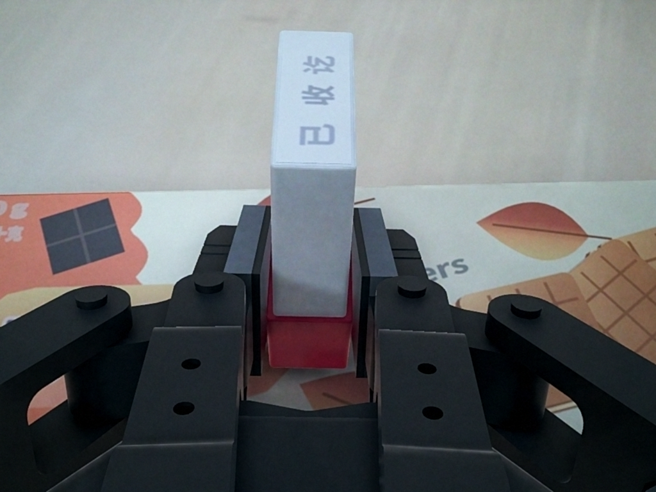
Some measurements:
Q1. distance from camera to the point at (x=470, y=100)?
A1. 29.1 centimetres

Q2. The point at (x=426, y=9) or the point at (x=266, y=125): which one is farther away from the camera?
A2. The point at (x=426, y=9)

Q3. Using depth, how far is the point at (x=545, y=343) from the point at (x=266, y=125)?
A3. 19.3 centimetres

Q4. How far is the point at (x=293, y=452) located from the point at (x=470, y=100)?
A4. 23.3 centimetres

Q5. At what distance from the camera does the point at (x=293, y=452) appear?
A5. 8.4 centimetres

Q6. Which one is more distant from the lens: the point at (x=545, y=343) or the point at (x=54, y=289)?
A6. The point at (x=54, y=289)

